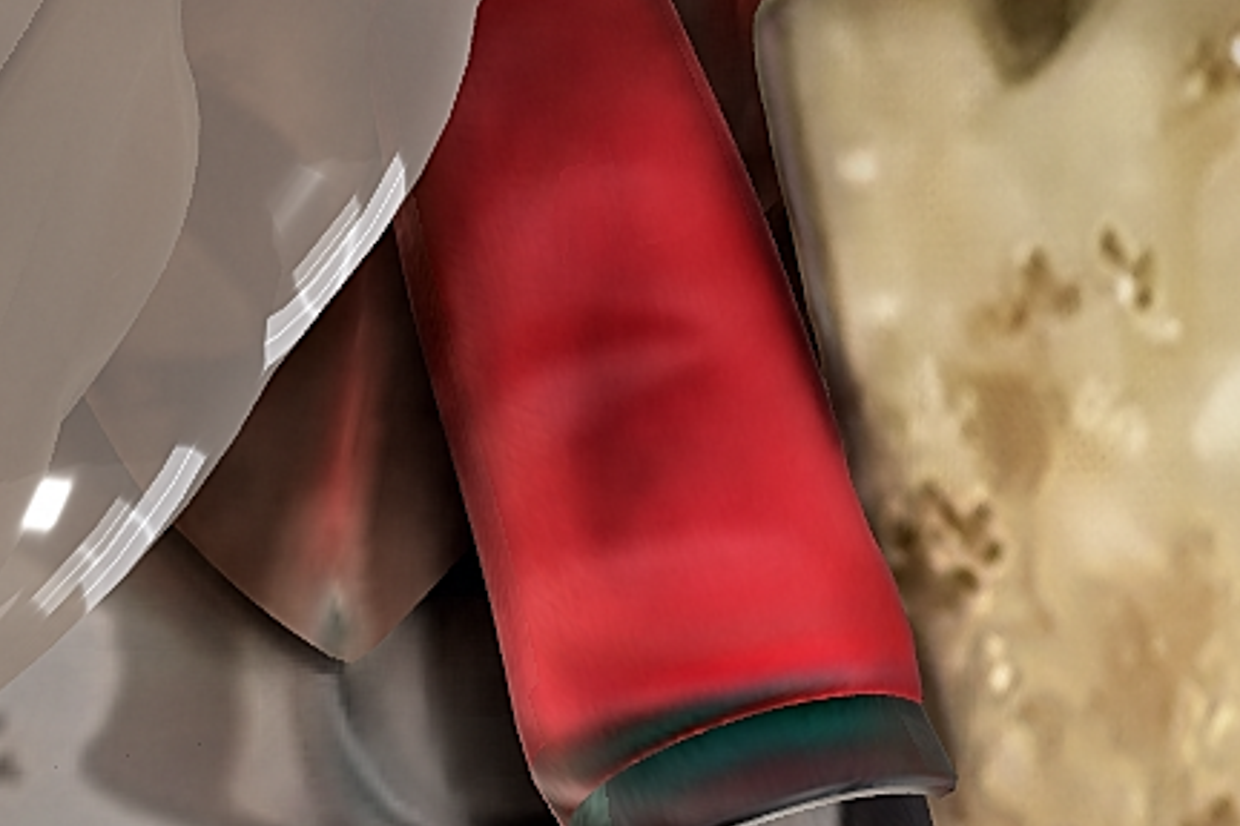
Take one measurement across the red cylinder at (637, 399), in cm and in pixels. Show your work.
Physical size ≈ 4.4 cm
Endpoints: (453, 460), (808, 343)
Size in the image = √((808 - 453)² + (460 - 343)²) = 374 px
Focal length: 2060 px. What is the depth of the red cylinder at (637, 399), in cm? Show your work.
Distance from the camera = focal length · physical size / size in the image = 2060 · 4.4 / 374 = 24.2 cm
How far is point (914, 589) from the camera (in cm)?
22.9
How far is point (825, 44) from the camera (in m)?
0.255
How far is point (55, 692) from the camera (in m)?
0.236
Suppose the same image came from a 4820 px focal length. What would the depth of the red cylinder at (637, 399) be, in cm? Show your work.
Distance from the camera = focal length · physical size / size in the image = 4820 · 4.4 / 374 = 56.7 cm
